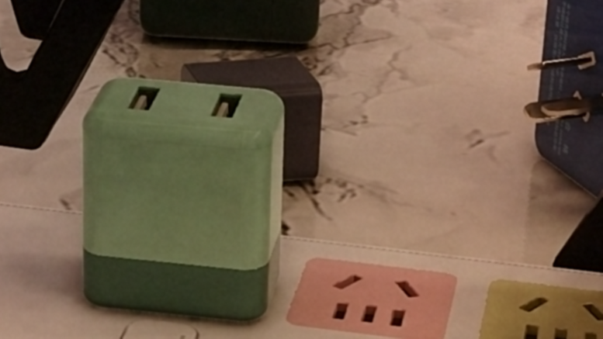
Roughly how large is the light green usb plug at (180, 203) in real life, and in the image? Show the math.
True span: about 5.0 cm
Edge pixels: (177, 314), (184, 82)
Apparent span = sqrt((184 - 177)^2 + (314 - 82)^2) = 232 px
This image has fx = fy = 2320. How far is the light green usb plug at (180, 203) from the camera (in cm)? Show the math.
Distance from the camera = focal length * true span / apparent span = 2320 * 5.0 / 232 = 50.0 cm
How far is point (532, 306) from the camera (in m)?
0.516
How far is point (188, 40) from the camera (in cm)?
75.0
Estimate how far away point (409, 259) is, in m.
0.532
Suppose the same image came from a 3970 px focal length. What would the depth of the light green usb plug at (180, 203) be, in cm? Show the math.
Distance from the camera = focal length * true span / apparent span = 3970 * 5.0 / 232 = 85.6 cm
